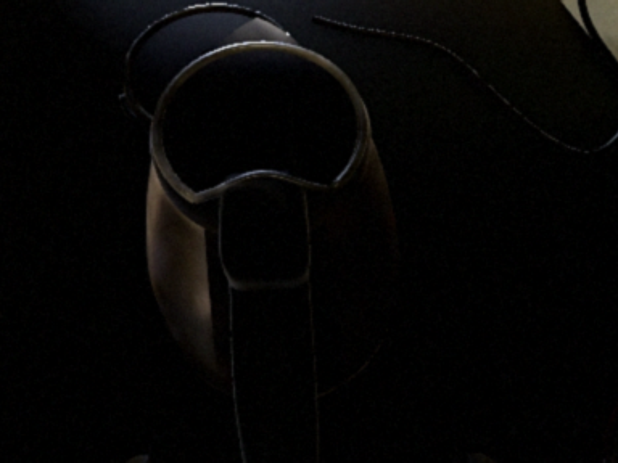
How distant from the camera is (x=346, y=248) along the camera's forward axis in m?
0.22

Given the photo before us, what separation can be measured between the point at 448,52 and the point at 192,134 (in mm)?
347

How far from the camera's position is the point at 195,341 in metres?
0.27

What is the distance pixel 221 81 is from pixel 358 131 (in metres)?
0.06

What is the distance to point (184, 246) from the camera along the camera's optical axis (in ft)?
0.70

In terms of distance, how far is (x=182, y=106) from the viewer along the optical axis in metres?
0.21

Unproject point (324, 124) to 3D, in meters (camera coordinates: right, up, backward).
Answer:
(0.006, 0.040, -0.202)

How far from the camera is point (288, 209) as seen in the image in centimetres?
17.8

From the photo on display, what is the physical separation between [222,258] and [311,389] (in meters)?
0.06

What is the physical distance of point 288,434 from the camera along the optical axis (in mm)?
197

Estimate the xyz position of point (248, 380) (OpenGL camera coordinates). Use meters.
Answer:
(-0.021, -0.052, -0.189)

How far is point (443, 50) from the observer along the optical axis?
0.48m

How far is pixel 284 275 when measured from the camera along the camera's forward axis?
0.595 feet

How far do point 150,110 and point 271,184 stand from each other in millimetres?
291

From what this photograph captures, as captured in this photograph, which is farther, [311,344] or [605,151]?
[605,151]

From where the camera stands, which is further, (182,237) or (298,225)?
(182,237)

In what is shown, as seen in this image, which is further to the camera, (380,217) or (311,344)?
(380,217)
